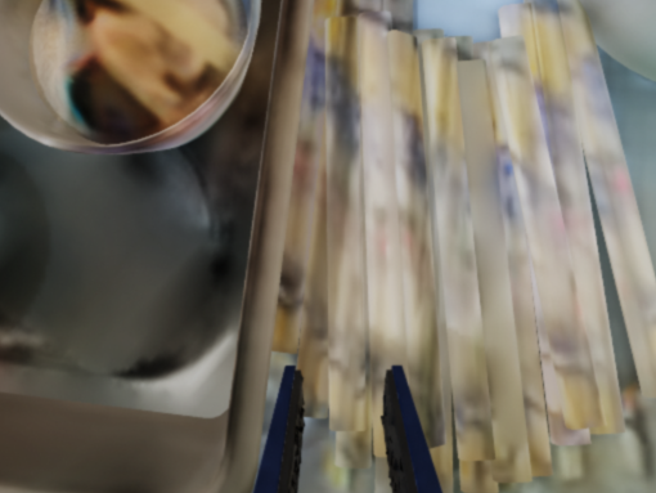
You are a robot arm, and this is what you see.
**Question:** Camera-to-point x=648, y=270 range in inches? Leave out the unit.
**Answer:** 7.1

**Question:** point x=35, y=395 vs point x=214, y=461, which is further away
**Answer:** point x=35, y=395

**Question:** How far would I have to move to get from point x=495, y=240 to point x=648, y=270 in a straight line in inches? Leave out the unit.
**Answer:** 3.1

